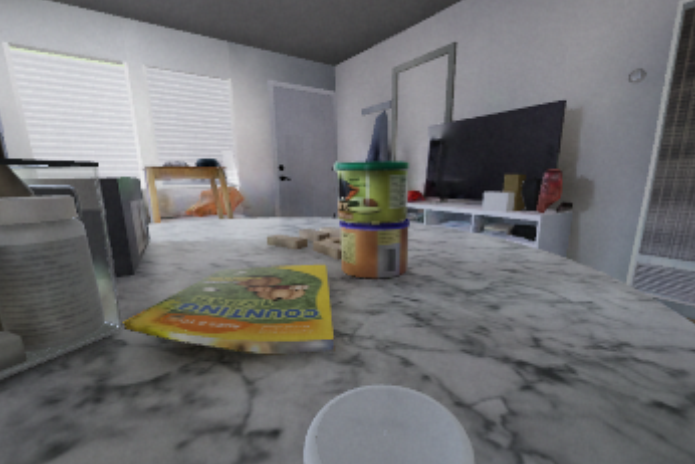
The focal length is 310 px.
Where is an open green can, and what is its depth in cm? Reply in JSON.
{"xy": [360, 189], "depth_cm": 33.9}
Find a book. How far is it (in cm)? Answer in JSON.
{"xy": [266, 314], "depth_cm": 24.6}
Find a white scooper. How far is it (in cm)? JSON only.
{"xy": [390, 460], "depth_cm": 7.6}
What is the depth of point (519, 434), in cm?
14.3
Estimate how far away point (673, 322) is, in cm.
25.2
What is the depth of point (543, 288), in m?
0.331
